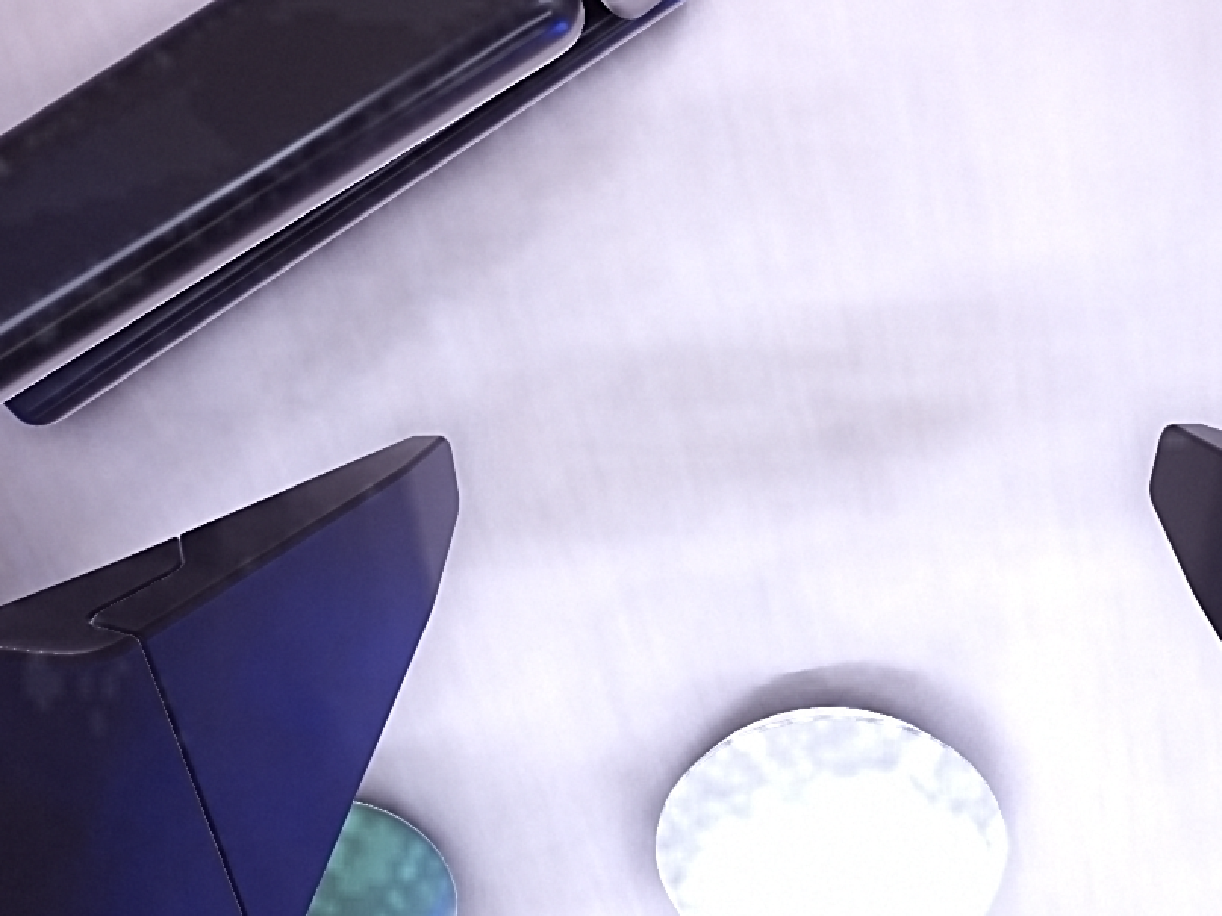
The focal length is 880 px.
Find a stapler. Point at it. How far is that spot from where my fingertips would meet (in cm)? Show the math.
Where the fingertips would meet: pixel (806, 470), depth ~ 11.1 cm
Stapler: pixel (371, 17), depth ~ 9.5 cm
Ahead = object depth - fingertip depth = 9.5 - 11.1 = -1.6 cm
Right of the fingertips ~ -4.8 cm
Down from the fingertips ~ -5.0 cm
Distance = sqrt(ahead**2 + right**2 + down**2) = sqrt((-1.6)**2 + (-4.8)**2 + (-5.0)**2) = 7.1 cm
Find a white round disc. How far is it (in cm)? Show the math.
Position in the image: (810, 810)
Edge pixels: (672, 790), (985, 910)
Apparent size = sqrt((985 - 672)**2 + (910 - 790)**2) = 335 px
True size ~ 5.1 cm
Distance = focal length * true size / apparent size = 880 * 5.1 / 335 = 13.4 cm
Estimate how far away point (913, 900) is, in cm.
13.3
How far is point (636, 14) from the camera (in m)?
0.113
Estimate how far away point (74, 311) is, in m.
0.099
